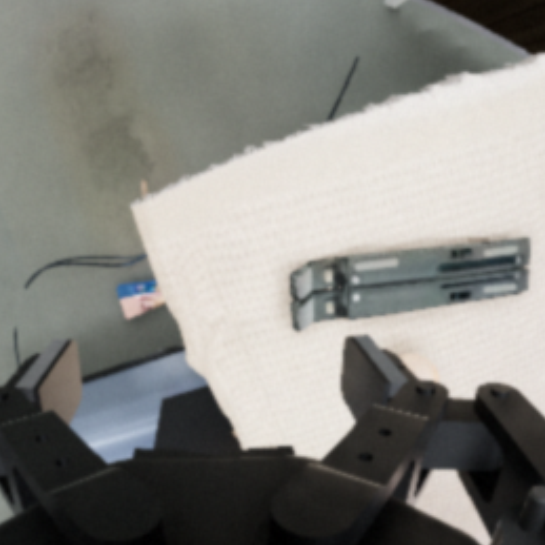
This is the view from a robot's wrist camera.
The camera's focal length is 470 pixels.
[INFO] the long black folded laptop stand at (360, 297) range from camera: 17.9 inches
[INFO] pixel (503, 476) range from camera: 3.4 inches
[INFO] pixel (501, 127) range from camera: 17.9 inches
